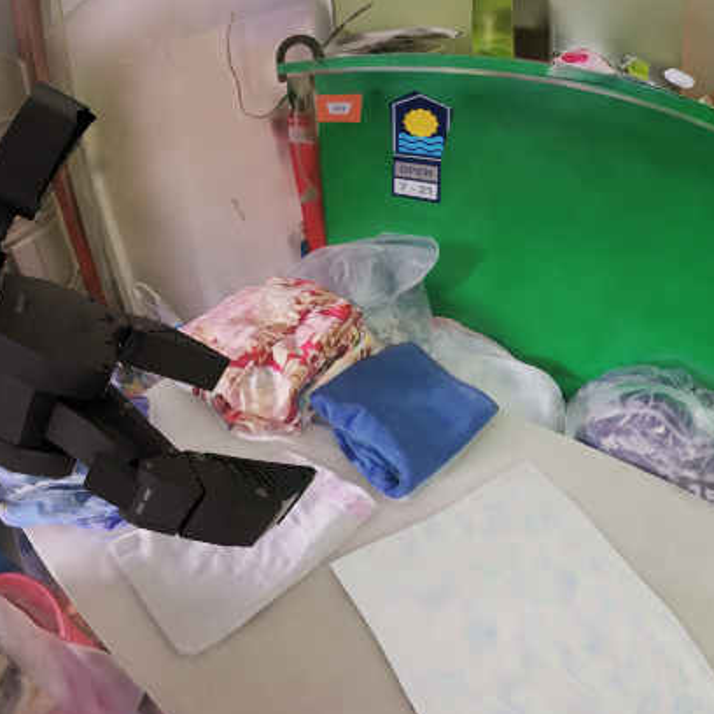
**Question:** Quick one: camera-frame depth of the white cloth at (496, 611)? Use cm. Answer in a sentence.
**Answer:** The white cloth at (496, 611) sits 36.0 cm from the camera.

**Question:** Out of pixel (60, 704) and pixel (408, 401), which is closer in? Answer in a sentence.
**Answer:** Of pixel (60, 704) and pixel (408, 401), the shallower in depth is pixel (60, 704).

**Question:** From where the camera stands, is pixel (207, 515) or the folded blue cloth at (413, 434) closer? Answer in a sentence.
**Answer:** Comparing pixel (207, 515) with the folded blue cloth at (413, 434), the nearer to the camera is pixel (207, 515).

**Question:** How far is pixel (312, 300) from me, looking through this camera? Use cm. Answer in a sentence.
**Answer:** Pixel (312, 300) has a depth from the camera of 65.0 cm.

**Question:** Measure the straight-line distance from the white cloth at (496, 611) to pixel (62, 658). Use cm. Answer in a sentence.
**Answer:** The direct distance between the white cloth at (496, 611) and pixel (62, 658) works out to 53.6 cm.

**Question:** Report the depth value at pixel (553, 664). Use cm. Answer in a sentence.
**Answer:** From the lens, pixel (553, 664) is about 30.7 cm away.

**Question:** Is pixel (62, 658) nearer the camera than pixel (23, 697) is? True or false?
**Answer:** False

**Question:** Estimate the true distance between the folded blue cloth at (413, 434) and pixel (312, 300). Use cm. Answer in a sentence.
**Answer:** The Euclidean distance from the folded blue cloth at (413, 434) to pixel (312, 300) measures 27.2 cm.

